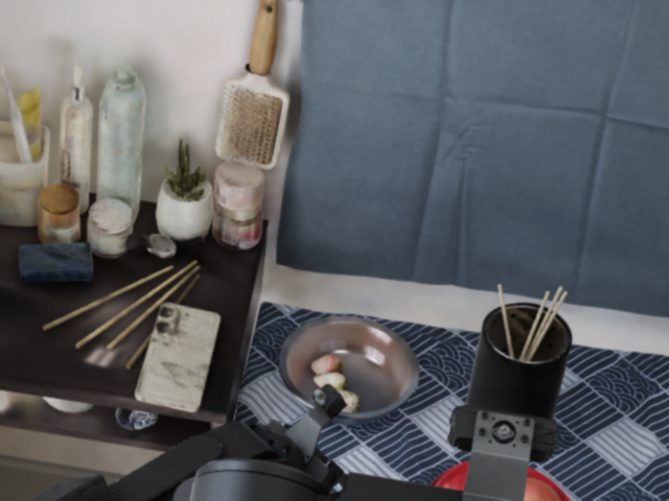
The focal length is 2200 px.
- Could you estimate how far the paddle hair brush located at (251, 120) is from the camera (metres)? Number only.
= 2.74
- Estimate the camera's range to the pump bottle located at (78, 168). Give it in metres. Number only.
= 2.79
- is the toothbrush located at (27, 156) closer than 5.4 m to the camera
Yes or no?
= Yes.
